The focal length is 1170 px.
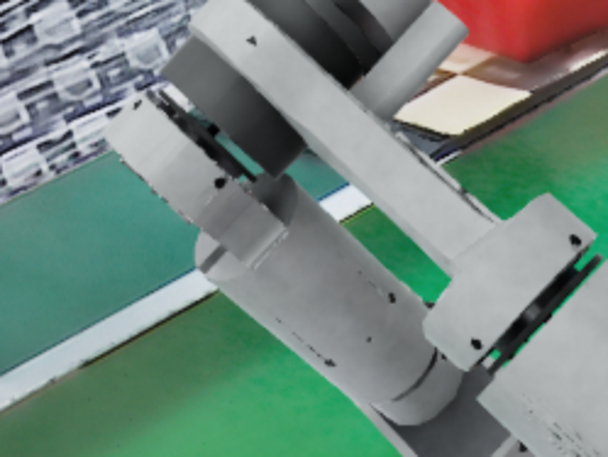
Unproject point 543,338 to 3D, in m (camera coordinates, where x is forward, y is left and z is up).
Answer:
(0.286, -0.058, -0.026)

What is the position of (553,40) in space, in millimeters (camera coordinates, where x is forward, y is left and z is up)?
(1217, -256, 194)

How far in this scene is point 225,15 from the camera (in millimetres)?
315

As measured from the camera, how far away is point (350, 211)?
3.440ft

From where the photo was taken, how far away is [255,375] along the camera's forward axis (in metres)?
0.868

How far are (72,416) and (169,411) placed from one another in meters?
0.081

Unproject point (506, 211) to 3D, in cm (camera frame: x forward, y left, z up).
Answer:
(98.8, -16.9, 1.4)

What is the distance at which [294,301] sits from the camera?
34.8 cm

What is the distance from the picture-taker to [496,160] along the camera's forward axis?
1.072m

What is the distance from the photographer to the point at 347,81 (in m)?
0.329

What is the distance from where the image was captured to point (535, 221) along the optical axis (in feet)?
0.975

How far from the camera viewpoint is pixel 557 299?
0.962 ft

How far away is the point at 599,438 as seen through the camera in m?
0.284
